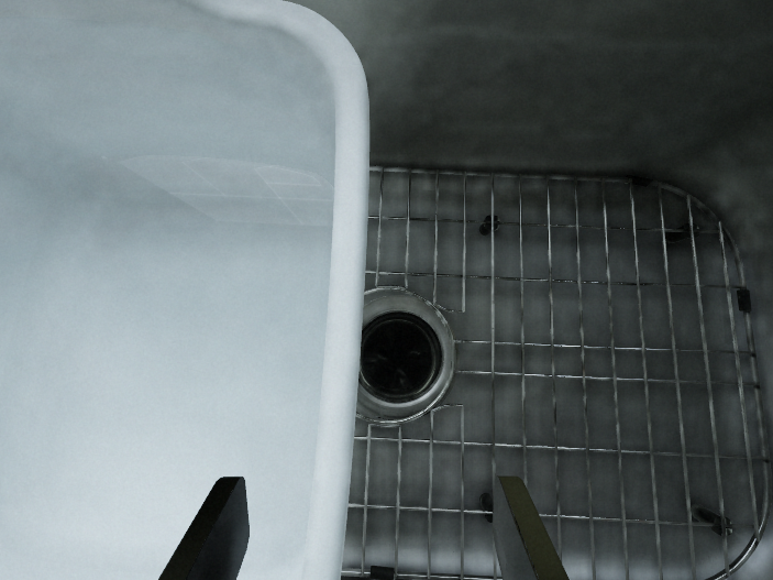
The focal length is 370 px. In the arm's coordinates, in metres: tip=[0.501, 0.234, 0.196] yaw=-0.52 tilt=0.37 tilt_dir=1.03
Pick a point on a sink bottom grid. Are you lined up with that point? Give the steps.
Sink bottom grid: pixel (689, 229)
Where the gripper would land: (381, 374)
Offset right in the picture ~ 0.292 m
Offset up in the picture ~ 0.140 m
Picture right, in the arm's axes = (cos(yaw), sin(yaw)) = (cos(-0.52), sin(-0.52)) = (0.868, -0.497)
Picture up, in the arm's axes = (-sin(yaw), cos(yaw)) = (0.497, 0.868)
Move = offset right * picture right + offset up * picture up = 0.292 * (0.868, -0.497) + 0.140 * (0.497, 0.868) = (0.323, -0.024) m
Goal = tip + move = (0.501, 0.234) + (0.323, -0.024) = (0.824, 0.210) m
Length of the move = sqrt(0.323**2 + (-0.024)**2) = 0.324 m
Lined up (within 0.02 m)? 0.324 >= 0.02, so no
